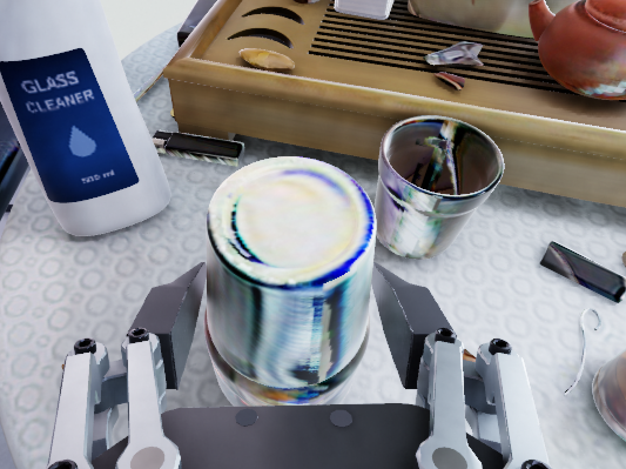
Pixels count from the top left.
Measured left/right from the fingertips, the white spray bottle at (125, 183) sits 10.4 cm to the left.
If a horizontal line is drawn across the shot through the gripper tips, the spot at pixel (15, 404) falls below it.
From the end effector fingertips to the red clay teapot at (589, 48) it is 25.3 cm.
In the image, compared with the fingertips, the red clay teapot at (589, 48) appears higher.
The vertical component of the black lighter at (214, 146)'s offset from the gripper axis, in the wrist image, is 1.0 cm up.
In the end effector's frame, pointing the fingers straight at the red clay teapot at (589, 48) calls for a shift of 19.4 cm to the right and 8.3 cm up.
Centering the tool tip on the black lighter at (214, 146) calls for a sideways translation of 5.7 cm to the left.
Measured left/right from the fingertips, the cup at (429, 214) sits 8.4 cm to the right.
